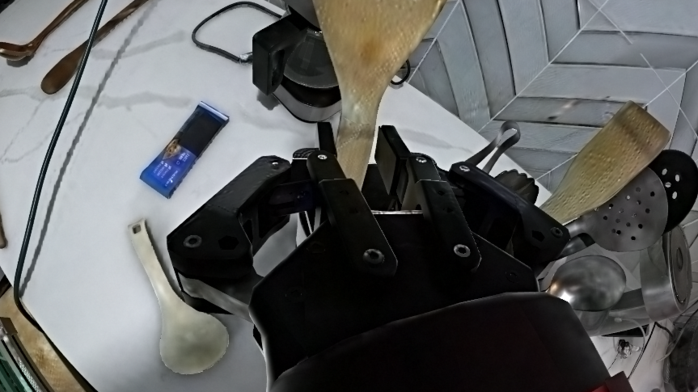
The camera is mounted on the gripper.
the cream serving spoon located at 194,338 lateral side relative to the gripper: Left
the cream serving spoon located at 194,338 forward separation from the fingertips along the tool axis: 0.3 in
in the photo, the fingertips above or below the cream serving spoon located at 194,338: Above
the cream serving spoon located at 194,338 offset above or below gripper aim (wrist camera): Down: 9.7 in
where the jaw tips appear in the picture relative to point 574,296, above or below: Above
